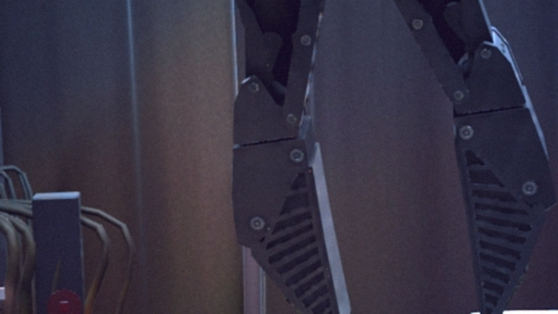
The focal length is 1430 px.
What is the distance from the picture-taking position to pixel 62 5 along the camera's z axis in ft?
6.956

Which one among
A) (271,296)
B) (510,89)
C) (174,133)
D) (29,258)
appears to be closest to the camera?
(510,89)

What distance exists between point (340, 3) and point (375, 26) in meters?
0.068

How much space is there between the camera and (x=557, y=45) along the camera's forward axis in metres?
2.336

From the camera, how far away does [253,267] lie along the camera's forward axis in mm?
1947

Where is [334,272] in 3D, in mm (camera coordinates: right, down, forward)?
(19, 39, 486)

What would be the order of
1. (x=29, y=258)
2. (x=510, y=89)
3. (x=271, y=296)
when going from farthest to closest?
(x=271, y=296)
(x=29, y=258)
(x=510, y=89)

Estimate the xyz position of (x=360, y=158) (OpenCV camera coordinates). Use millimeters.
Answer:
(132, 2, 2326)

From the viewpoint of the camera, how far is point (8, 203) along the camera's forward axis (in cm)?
160.1

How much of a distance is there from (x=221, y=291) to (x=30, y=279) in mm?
471

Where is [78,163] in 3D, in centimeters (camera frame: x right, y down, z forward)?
(-30.0, 0.9, 214.2)

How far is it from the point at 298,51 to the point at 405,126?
1.880 meters

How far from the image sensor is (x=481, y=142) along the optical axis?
0.458 meters

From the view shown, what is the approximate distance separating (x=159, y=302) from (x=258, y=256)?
1.580 metres

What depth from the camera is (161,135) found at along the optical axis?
200.0 centimetres

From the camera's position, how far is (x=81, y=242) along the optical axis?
1.572m

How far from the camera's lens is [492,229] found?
467 millimetres

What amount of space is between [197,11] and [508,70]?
1536 mm

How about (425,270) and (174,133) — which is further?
(425,270)

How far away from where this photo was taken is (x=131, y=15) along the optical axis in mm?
2044

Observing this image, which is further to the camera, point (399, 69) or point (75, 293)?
point (399, 69)

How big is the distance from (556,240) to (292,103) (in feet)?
6.389

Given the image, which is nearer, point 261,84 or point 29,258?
point 261,84
